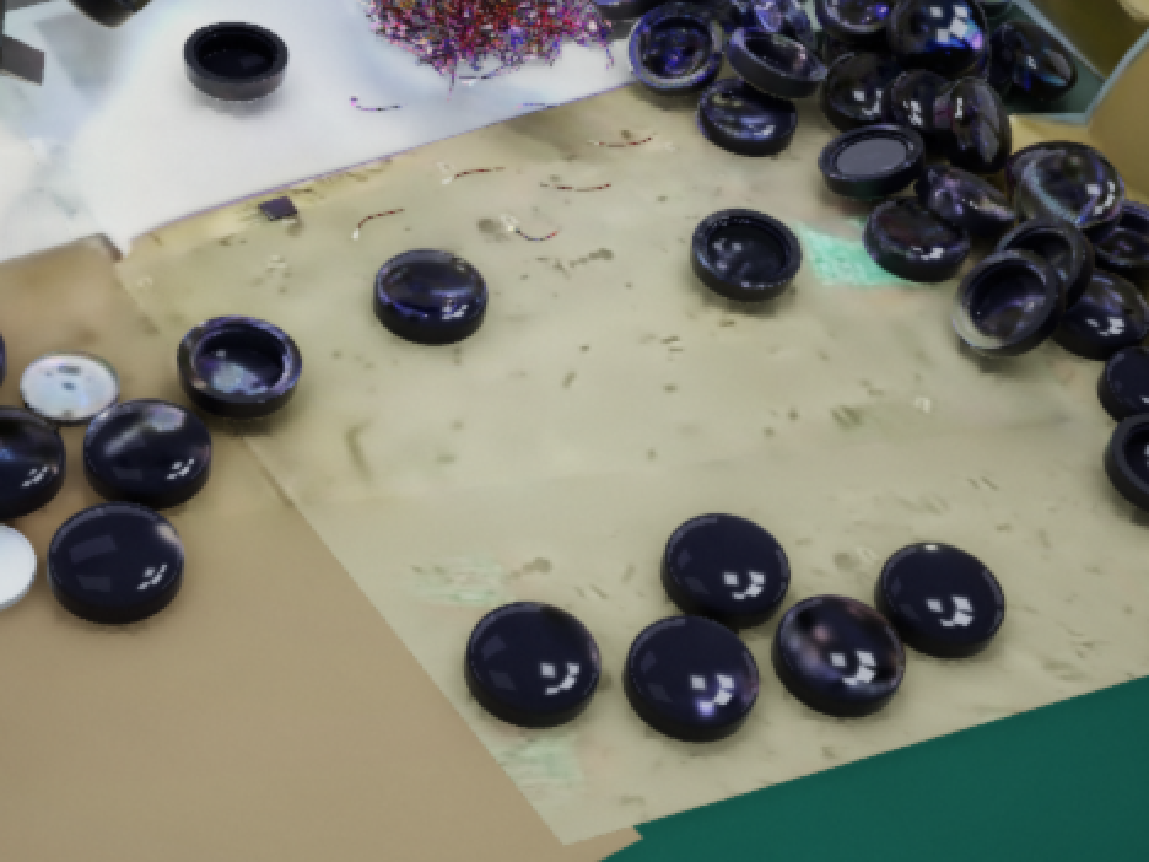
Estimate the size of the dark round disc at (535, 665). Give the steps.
Physical span ≈ 6.3 cm
Endpoints: (464, 665), (601, 665)
Span in pixels = 601 - 464 = 137 px
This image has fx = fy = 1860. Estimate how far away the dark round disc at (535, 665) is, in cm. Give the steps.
Depth = focal length · physical span / span in pixels = 1860 · 6.3 / 137 = 85.5 cm
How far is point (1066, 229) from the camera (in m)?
1.060
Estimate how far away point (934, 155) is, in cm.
115.1
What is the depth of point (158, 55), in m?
1.146
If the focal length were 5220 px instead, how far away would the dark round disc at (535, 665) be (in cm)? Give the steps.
Depth = focal length · physical span / span in pixels = 5220 · 6.3 / 137 = 240.0 cm
